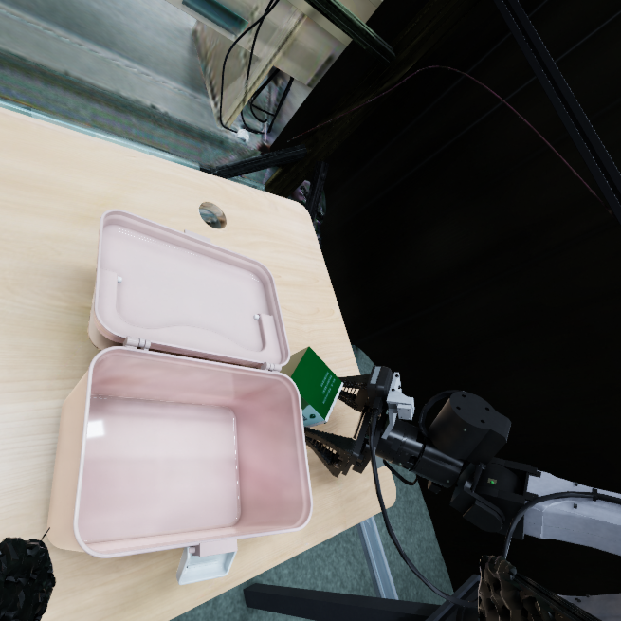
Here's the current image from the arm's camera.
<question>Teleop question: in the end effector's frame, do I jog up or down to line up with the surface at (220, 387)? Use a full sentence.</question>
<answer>In gripper coordinates, the vertical direction toward the surface at (220, 387) is down.</answer>
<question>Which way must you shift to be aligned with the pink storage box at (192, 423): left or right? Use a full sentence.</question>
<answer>Aligning the TCP with the pink storage box at (192, 423) requires a shift to the left.</answer>
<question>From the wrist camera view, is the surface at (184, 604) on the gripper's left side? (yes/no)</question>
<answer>yes</answer>
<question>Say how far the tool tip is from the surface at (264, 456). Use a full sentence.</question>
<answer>Measured at the fingertips, my distance to the surface at (264, 456) is 37.3cm.</answer>
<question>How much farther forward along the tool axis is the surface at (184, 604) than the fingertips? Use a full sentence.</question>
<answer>For the fingertips to be even with the surface at (184, 604), the arm must advance 25.1cm.</answer>
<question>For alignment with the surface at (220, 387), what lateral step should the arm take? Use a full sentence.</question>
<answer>The arm's lateral step to align the jaws with the surface at (220, 387) is 5.9cm to the left.</answer>
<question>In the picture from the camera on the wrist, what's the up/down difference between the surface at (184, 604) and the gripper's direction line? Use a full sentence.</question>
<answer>Aligning the fingers with the surface at (184, 604), as seen in the wrist camera, takes a vertical move of 28.3cm down.</answer>
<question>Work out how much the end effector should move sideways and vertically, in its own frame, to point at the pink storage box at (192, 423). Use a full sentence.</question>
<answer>The sideways and vertical offset from the gripper's axis to the pink storage box at (192, 423) is 9.8cm to the left and 13.7cm down.</answer>
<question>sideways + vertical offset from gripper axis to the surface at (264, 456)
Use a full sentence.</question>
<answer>The alignment correction needed for the surface at (264, 456) in the tool frame is 1.0cm to the left and 16.5cm down.</answer>
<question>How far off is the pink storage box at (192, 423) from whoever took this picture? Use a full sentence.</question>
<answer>The pink storage box at (192, 423) appears at a camera distance of 47.1cm.</answer>
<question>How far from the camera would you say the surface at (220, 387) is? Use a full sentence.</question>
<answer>Relative to the camera, the surface at (220, 387) sits at a depth of 43.4cm.</answer>
